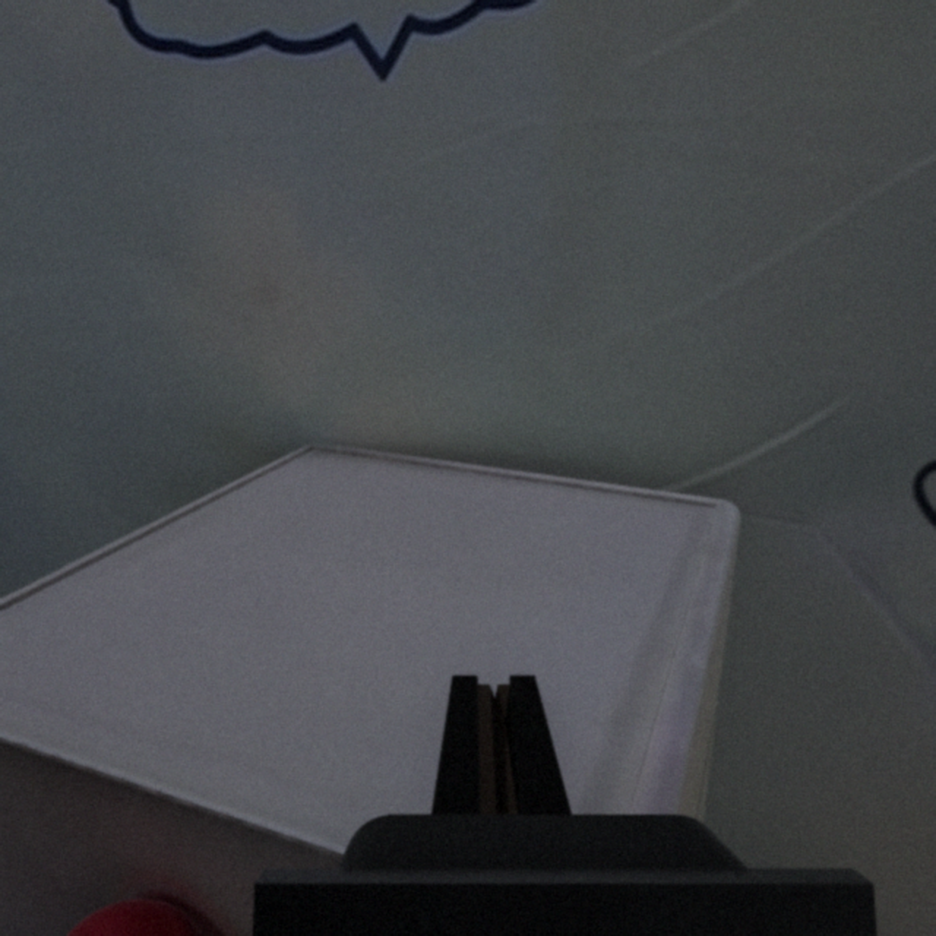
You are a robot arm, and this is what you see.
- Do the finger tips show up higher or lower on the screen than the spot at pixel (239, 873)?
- higher
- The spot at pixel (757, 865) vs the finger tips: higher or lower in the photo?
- lower
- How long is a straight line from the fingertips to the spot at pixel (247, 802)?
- 48 millimetres
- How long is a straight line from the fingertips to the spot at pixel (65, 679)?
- 109 millimetres
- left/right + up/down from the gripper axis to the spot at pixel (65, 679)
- left by 96 millimetres, then down by 16 millimetres
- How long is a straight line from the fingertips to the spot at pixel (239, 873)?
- 58 millimetres
